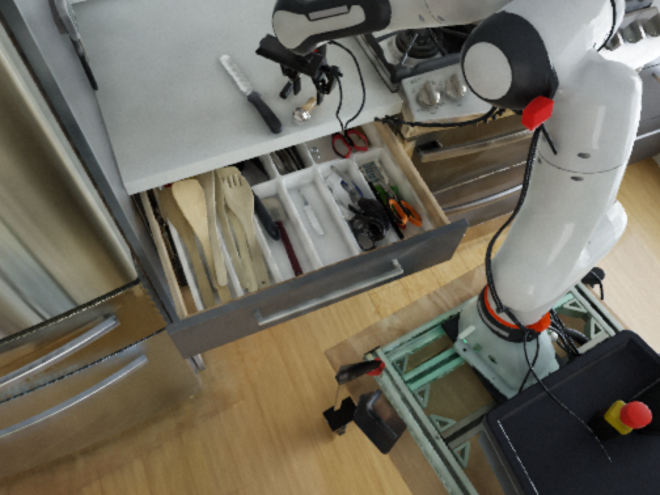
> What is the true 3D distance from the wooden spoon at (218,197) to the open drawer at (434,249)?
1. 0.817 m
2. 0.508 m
2.
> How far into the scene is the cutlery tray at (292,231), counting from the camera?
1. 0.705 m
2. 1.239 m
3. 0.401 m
2.
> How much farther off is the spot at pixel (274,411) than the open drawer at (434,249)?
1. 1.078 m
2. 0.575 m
2.
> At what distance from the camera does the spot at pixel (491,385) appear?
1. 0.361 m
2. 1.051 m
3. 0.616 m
2.
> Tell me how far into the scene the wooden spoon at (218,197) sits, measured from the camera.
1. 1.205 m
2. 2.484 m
1.
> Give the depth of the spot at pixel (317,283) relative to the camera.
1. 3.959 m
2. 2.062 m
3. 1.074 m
3.
